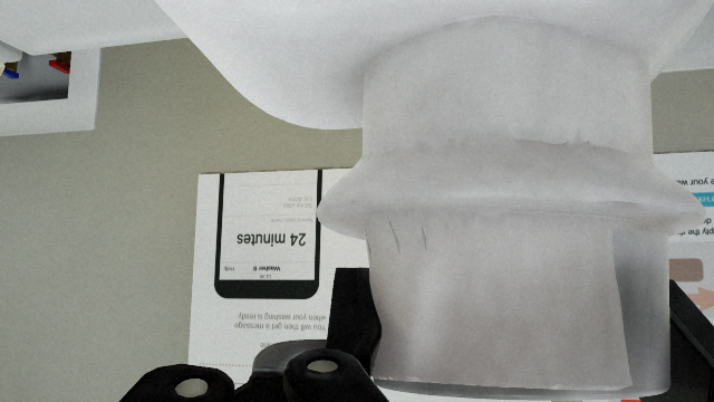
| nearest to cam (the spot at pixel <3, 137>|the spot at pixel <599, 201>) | spot at pixel <599, 201> |
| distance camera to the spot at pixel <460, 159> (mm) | 128 |
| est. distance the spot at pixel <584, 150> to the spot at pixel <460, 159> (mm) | 20 |
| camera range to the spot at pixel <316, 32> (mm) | 138 |
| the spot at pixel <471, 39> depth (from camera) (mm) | 134 |
